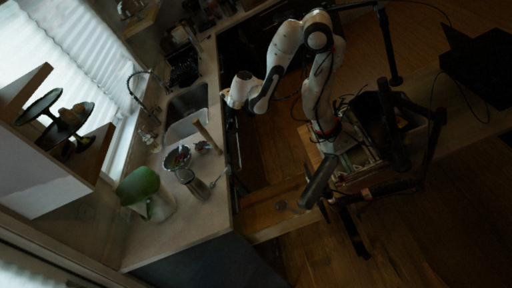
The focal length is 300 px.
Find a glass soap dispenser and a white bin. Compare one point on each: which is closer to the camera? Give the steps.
Glass soap dispenser: at (155, 149), depth ~ 206.2 cm
White bin: at (148, 191), depth ~ 143.6 cm
Depths: 143.6 < 206.2
Closer: white bin
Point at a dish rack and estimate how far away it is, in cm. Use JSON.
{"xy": [177, 59], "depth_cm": 283.1}
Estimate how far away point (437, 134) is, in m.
0.860
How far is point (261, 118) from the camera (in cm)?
337.4
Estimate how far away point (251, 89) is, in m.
1.371
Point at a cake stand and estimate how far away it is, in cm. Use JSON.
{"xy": [50, 143], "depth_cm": 123.2}
